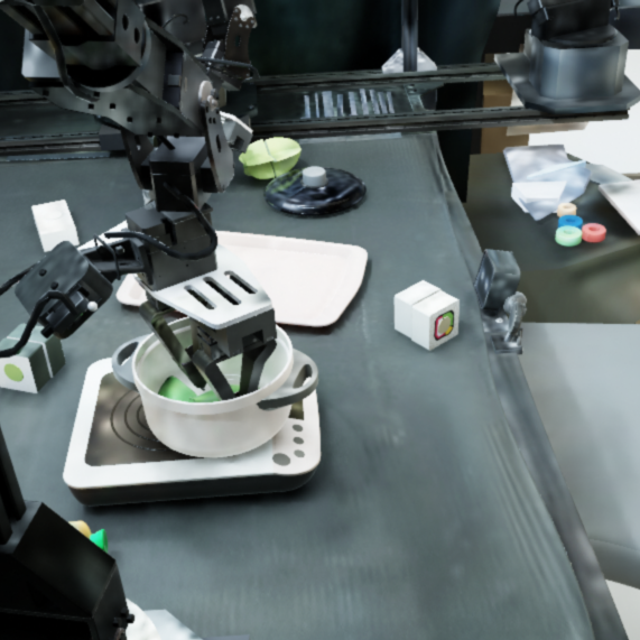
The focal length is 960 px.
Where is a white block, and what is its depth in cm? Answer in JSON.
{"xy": [432, 325], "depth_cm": 82.1}
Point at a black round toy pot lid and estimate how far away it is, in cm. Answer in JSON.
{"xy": [299, 188], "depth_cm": 107.4}
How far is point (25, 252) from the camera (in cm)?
101.0
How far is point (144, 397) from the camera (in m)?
0.671
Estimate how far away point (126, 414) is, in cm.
72.6
